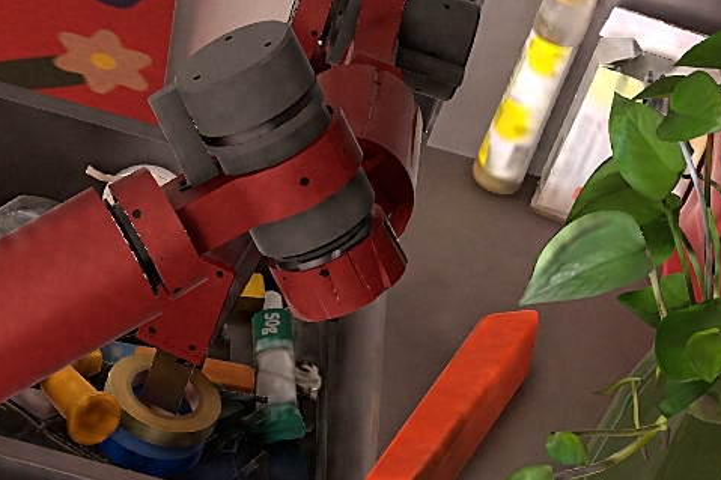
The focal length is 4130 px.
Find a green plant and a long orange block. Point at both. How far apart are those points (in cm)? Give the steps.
Green plant: at (690, 396), depth ≈ 226.9 cm
Long orange block: at (444, 453), depth ≈ 239.5 cm
Difference in the image plane ≈ 13.1 cm
Depth difference = 239.5 − 226.9 = 12.6 cm
Total distance = √(difference in the image plane² + depth difference²) = √(13.1² + 12.6²) = 18.2 cm
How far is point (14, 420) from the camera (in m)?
2.510
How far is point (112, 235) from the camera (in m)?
2.054
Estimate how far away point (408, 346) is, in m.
2.519
